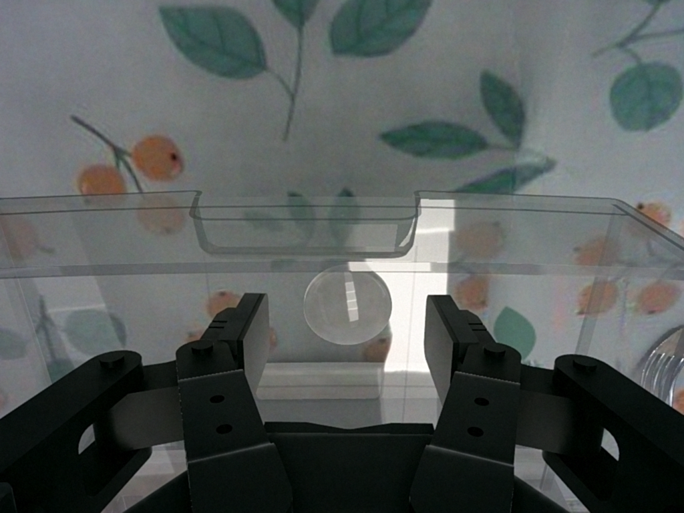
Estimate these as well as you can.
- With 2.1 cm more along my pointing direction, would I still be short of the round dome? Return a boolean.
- false
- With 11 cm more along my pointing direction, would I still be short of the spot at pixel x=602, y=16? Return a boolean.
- false
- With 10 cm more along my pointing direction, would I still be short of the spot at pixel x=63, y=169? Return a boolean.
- false
